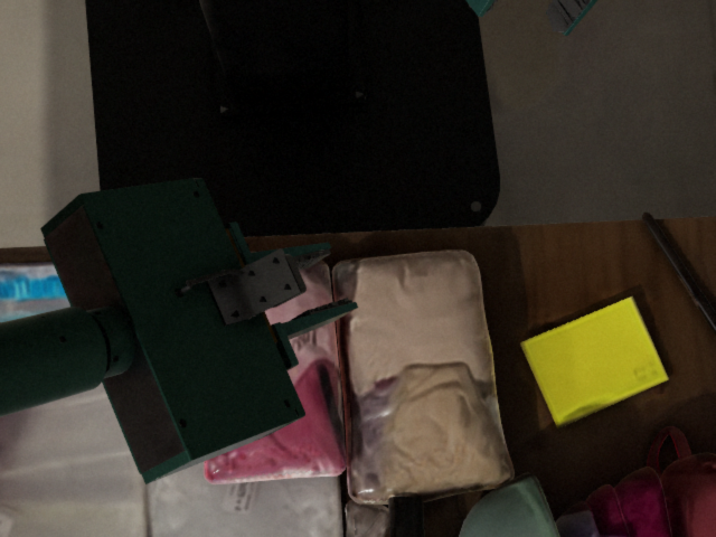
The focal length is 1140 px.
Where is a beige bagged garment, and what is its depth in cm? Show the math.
Location: (432, 399)
Endpoints: (409, 254), (432, 500)
Apparent span = sqrt((432 - 409)^2 + (500 - 254)^2) = 247 px
True span: about 19.5 cm
Depth = focal length * true span / apparent span = 1140 * 19.5 / 247 = 90.0 cm
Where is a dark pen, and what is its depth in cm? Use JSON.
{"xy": [666, 247], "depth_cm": 96.1}
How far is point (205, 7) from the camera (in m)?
1.063
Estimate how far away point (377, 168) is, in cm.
133.2
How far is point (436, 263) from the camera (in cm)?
91.0
